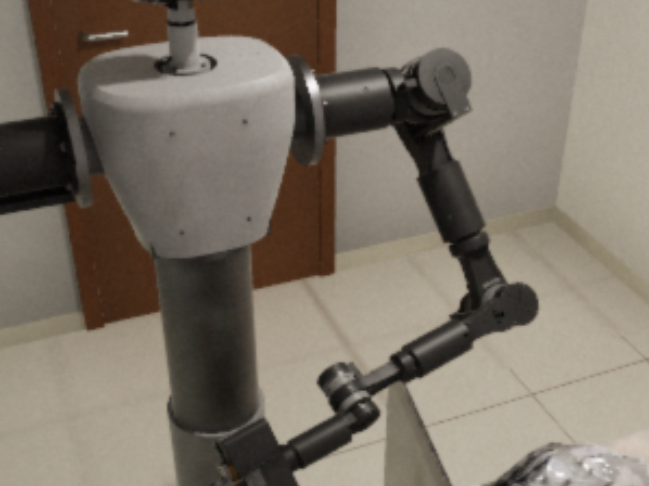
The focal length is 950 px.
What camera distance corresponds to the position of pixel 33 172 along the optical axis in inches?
53.24

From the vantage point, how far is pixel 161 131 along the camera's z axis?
133.3 cm

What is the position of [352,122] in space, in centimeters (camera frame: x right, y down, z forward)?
(4.6, -19.1, 151.1)

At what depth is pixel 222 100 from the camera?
1.343 m

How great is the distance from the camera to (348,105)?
4.904 ft

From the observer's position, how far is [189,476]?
1.766 metres

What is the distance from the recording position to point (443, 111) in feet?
5.086

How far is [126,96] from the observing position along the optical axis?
131.3cm

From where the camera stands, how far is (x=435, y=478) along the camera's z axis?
5.170 ft

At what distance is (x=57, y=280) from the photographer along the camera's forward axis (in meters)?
3.188
